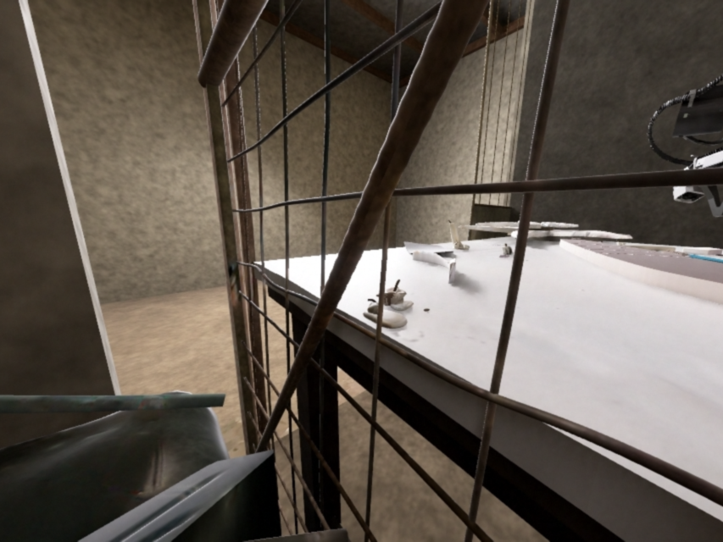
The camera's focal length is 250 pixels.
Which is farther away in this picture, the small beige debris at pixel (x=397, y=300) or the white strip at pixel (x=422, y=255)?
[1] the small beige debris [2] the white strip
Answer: 2
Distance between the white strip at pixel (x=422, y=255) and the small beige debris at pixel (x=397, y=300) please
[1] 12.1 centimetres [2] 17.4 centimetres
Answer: 2
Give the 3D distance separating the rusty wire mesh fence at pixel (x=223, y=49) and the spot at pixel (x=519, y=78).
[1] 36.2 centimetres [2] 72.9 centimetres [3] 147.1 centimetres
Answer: 3
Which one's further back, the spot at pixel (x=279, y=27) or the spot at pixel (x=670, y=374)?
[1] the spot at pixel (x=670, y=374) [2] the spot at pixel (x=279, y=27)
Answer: 2
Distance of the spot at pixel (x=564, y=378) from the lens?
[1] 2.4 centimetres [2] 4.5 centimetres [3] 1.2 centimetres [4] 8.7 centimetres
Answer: 4
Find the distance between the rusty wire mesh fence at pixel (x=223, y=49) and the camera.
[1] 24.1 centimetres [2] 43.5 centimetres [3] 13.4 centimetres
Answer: 1
